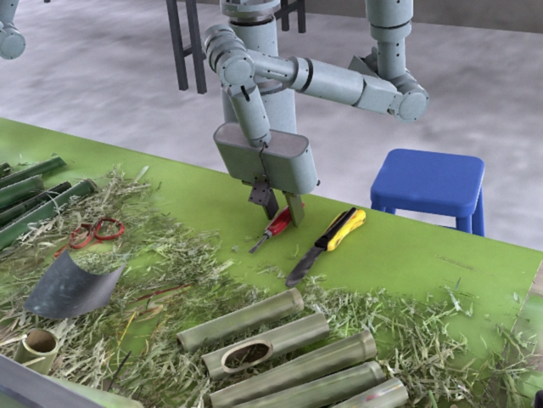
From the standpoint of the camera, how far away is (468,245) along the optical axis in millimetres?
1053

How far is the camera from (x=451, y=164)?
1.896m

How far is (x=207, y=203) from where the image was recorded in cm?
121.5

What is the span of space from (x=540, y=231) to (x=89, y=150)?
1.665 meters

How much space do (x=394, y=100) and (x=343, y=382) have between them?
494 mm

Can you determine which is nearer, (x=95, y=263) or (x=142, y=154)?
(x=95, y=263)

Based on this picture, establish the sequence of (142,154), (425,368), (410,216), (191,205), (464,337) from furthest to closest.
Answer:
(410,216) → (142,154) → (191,205) → (464,337) → (425,368)

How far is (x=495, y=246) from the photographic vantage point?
104.6 centimetres

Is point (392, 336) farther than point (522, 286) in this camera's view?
No

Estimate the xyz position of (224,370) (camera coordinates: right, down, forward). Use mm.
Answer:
(-58, 206, 830)

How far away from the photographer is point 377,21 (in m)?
1.038

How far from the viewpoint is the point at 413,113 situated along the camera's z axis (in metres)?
1.113

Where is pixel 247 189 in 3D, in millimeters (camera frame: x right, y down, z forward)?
(-45, -28, 1250)

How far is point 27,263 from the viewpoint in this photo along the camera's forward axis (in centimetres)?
109.3

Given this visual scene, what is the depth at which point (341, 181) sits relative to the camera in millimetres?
2785

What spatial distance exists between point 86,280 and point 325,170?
194.3 centimetres

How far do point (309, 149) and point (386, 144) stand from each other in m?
2.126
